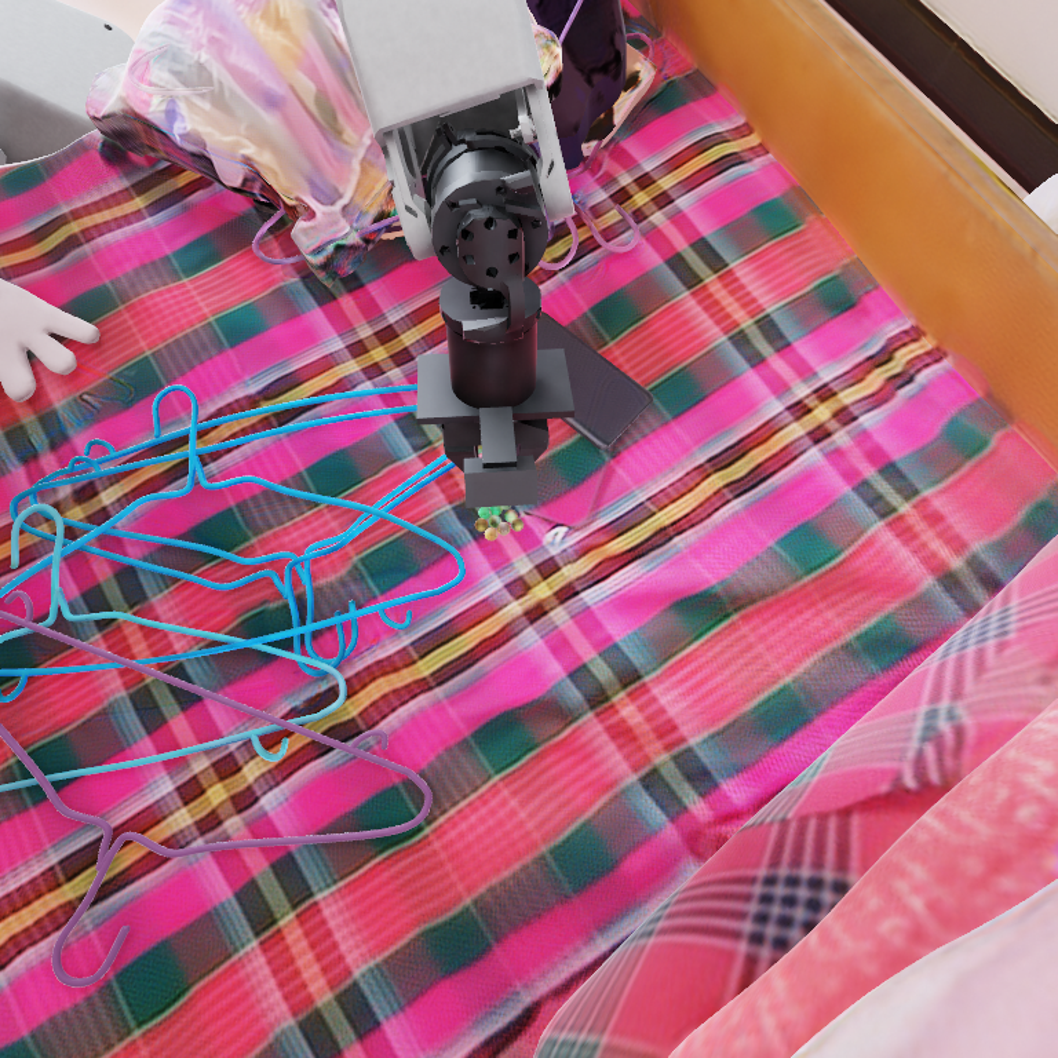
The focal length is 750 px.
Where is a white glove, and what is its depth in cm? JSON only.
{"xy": [28, 316], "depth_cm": 71.1}
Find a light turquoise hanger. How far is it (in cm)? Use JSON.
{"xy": [61, 601], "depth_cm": 61.3}
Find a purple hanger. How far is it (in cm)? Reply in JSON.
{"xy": [25, 758], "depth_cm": 57.6}
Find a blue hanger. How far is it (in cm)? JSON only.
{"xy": [190, 482], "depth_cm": 64.7}
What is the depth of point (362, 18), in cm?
36.7
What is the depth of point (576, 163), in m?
0.78
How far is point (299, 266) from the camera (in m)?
0.74
